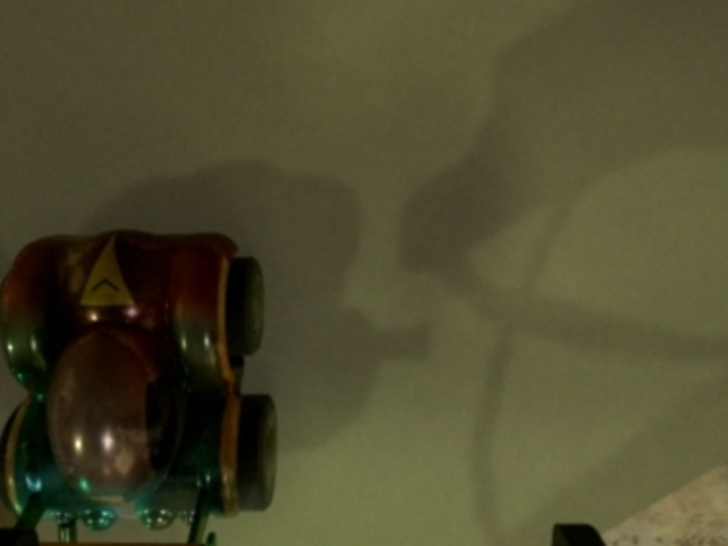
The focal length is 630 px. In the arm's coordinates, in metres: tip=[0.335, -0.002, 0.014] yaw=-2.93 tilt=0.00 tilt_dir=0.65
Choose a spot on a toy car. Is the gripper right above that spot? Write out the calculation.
Toy car: pixel (102, 375)
Spot straight below the gripper: (317, 402)
Gap right in the picture ≈ -0.042 m
Gap up in the picture ≈ 0.025 m
Picture right, in the arm's axes = (cos(yaw), sin(yaw)) = (cos(-2.93), sin(-2.93)) = (-0.978, -0.210)
Picture up, in the arm's axes = (-sin(yaw), cos(yaw)) = (0.210, -0.978)
Move = gap right * picture right + gap up * picture up = -0.042 * (-0.978, -0.210) + 0.025 * (0.210, -0.978) = (0.046, -0.016) m
Target = tip + move = (0.335, -0.002) + (0.046, -0.016) = (0.381, -0.018) m
Length of the move = sqrt(0.046^2 + (-0.016)^2) = 0.049 m
Lined up (within 0.02 m)? 0.049 >= 0.02, so no
